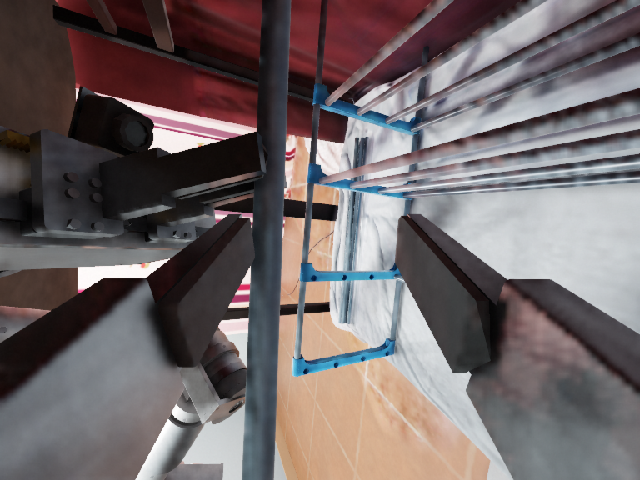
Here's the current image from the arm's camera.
Looking at this photo, would you say pixel <494, 161> is nearer to the camera than pixel <344, 348>?
A: Yes B: No
A

depth of the rod near <272, 39>
A: 6.5 cm B: 15.4 cm C: 10.0 cm
C

I'm trying to figure out if pixel <271, 95> or pixel <445, 431> is closer to the camera. Which?
A: pixel <271, 95> B: pixel <445, 431>
A

What's the depth to pixel <263, 432>?
A: 9.3 cm B: 19.6 cm
A

Is pixel <405, 307> more than 30 cm from where the picture was taken?
A: No B: Yes
B

what is distance between pixel <271, 95> and the rod near <272, 39>
A: 7.0 cm B: 4.1 cm C: 12.2 cm D: 2.3 cm
D

